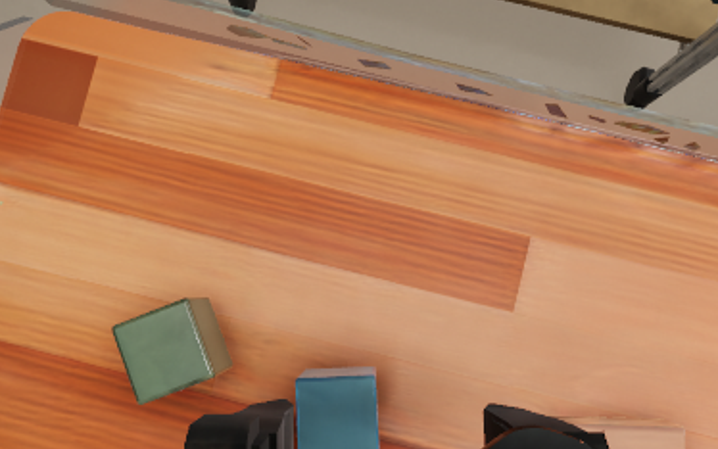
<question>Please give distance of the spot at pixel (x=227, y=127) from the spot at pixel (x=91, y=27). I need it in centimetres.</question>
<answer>Roughly 7.2 cm.</answer>
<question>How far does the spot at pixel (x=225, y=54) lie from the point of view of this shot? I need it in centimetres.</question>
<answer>Roughly 25.5 cm from the viewpoint.</answer>
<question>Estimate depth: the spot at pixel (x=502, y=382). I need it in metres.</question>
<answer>The camera is 0.237 m from the spot at pixel (x=502, y=382).</answer>
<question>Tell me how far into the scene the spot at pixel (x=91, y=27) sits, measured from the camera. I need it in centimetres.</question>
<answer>25.8 cm from the camera.</answer>
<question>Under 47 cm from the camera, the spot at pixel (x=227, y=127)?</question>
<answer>Yes.</answer>
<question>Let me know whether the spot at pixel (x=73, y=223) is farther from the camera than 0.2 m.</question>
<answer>Yes.</answer>
